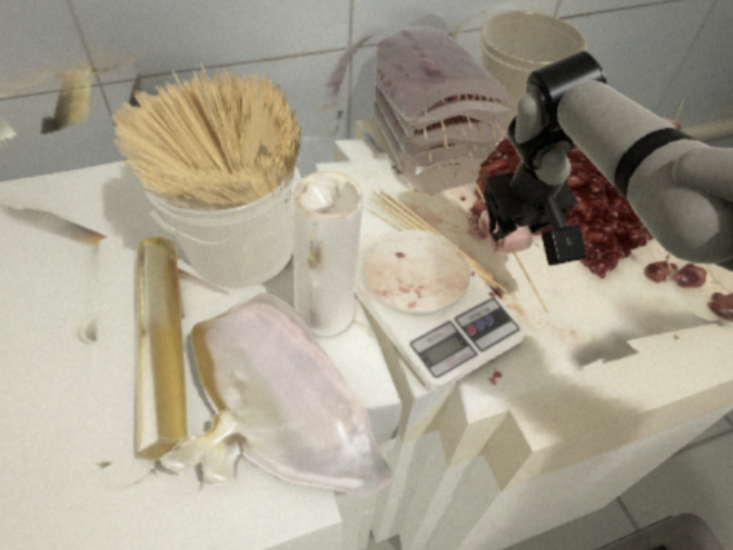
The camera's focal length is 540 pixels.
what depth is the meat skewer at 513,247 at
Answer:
750mm
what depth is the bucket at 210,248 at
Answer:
678mm
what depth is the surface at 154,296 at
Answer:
674mm
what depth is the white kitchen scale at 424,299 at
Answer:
715mm
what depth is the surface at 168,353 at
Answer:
630mm
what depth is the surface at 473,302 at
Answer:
737mm
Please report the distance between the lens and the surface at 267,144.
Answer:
705mm
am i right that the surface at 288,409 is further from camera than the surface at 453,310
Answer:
No
